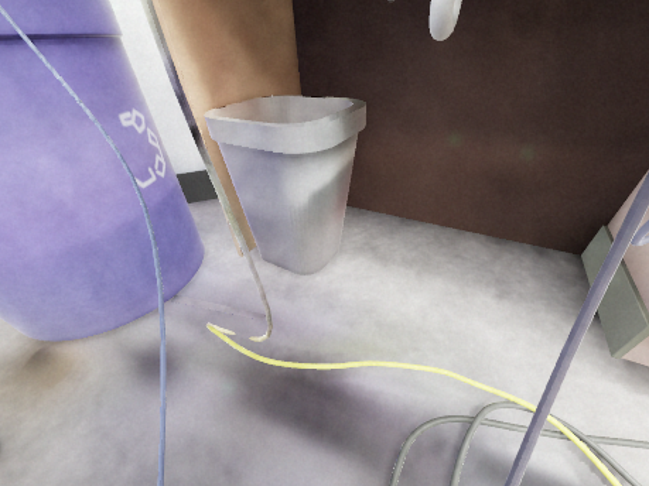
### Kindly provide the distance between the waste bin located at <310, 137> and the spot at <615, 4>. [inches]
23.5

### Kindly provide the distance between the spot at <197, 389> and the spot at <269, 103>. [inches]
26.0

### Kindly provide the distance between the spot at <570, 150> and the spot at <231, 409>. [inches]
35.6

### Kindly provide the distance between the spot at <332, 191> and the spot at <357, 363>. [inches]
14.2

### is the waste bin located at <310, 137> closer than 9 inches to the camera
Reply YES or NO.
NO

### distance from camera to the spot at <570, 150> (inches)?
24.0

